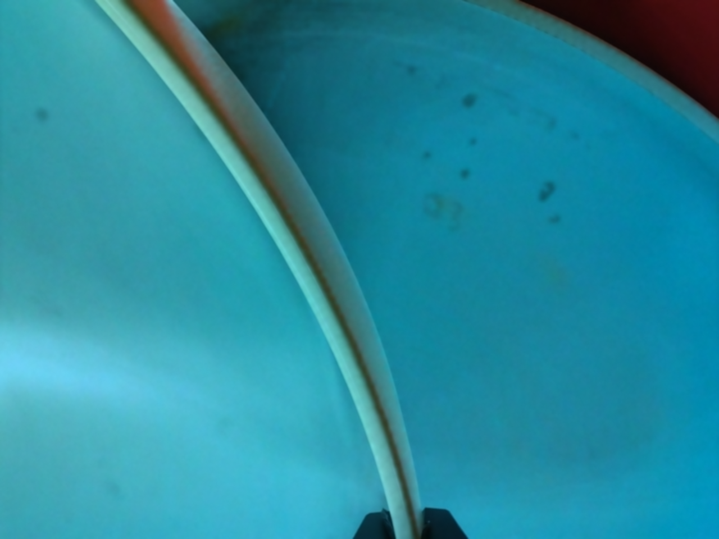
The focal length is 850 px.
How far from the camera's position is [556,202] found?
13.0 cm

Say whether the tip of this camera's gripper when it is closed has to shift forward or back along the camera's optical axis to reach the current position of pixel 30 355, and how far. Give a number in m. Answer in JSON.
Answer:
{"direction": "forward", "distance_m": 0.021}

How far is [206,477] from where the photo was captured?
0.378 feet

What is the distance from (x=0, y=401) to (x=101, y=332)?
2.6cm

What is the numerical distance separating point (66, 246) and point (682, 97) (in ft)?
0.250

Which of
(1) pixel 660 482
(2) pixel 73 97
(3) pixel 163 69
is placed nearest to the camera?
(3) pixel 163 69

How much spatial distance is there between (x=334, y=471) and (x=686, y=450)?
6.7 cm

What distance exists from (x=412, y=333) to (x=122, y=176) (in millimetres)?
68

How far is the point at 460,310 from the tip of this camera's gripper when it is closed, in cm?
5.6

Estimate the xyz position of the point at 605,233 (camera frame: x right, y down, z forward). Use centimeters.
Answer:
(3.7, -0.6, 13.0)

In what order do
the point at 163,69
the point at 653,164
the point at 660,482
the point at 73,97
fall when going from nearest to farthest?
the point at 163,69, the point at 73,97, the point at 653,164, the point at 660,482

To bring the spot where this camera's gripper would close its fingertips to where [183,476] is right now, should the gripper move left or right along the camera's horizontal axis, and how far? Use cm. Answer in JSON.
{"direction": "left", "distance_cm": 3.0}

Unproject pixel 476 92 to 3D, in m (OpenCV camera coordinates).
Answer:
(0.017, -0.027, 0.128)

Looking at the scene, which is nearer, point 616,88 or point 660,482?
point 616,88

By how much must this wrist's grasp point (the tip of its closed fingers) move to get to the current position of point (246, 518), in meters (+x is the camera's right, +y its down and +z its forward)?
(-0.021, 0.003, 0.020)

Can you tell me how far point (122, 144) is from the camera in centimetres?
9.6

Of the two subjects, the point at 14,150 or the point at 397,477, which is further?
the point at 14,150

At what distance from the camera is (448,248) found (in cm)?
14.1

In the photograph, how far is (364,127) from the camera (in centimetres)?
13.7

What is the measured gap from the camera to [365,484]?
0.105 m

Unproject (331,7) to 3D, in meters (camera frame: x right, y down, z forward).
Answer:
(-0.004, -0.039, 0.127)

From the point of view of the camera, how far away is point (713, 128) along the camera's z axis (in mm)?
99

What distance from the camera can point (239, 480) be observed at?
113mm

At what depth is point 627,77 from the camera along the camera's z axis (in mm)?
102

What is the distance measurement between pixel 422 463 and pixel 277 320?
74mm

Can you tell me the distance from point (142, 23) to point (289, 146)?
0.077 metres

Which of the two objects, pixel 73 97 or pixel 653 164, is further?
pixel 653 164
